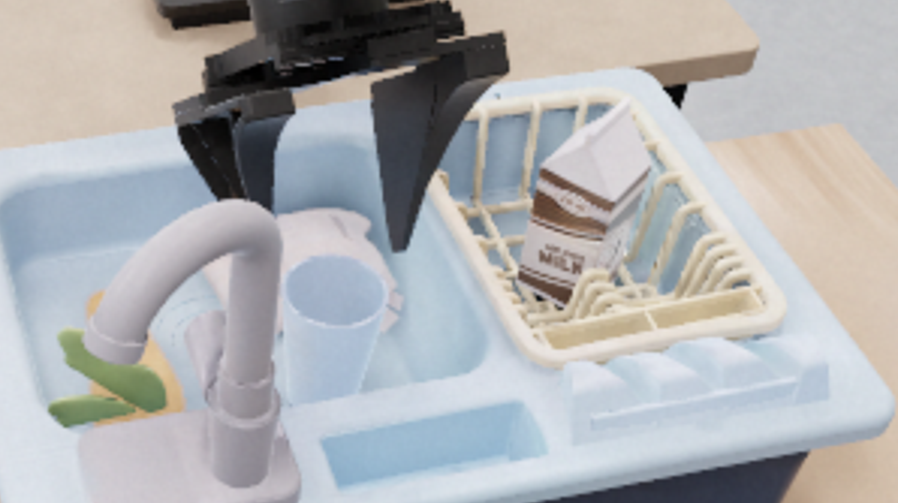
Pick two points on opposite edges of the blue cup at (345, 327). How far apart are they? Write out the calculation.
Actual size ≈ 4.3 cm
Edges: (283, 331), (379, 325)
Size in the image = √((379 − 283)² + (331 − 325)²) = 96 px
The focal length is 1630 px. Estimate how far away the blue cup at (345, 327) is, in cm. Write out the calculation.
Depth = focal length × actual size / size in the image = 1630 × 4.3 / 96 = 73.0 cm
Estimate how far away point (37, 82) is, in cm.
104.6
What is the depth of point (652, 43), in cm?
110.8
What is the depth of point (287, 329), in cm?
73.4
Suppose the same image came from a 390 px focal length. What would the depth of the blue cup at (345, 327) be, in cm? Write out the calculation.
Depth = focal length × actual size / size in the image = 390 × 4.3 / 96 = 17.5 cm
